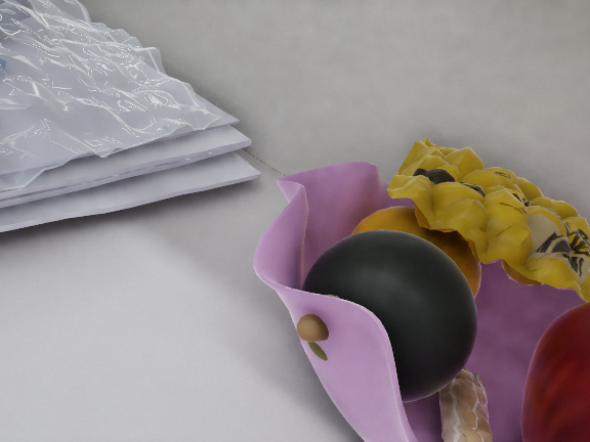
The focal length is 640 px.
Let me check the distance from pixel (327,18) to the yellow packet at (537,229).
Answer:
About 7 inches.
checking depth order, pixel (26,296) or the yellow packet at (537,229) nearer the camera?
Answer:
Pixel (26,296).
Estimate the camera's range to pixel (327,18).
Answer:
About 14 inches.
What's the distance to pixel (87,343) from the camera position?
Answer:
About 8 inches.
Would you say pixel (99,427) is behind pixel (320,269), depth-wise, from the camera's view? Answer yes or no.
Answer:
No.
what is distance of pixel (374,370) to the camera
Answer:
About 8 inches.
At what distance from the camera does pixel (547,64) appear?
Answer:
About 13 inches.
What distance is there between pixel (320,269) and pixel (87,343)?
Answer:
About 3 inches.
